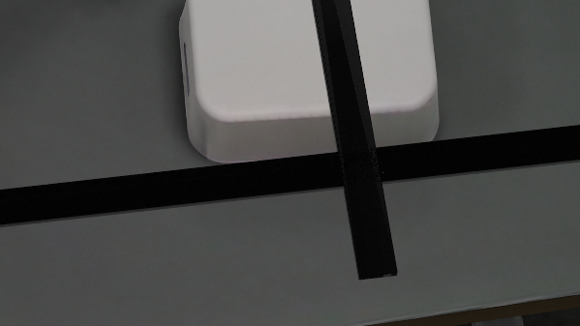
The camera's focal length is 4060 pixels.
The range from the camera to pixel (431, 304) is 442cm.
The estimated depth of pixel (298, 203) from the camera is 447cm.
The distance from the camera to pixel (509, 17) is 458cm.
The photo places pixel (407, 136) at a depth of 447cm.
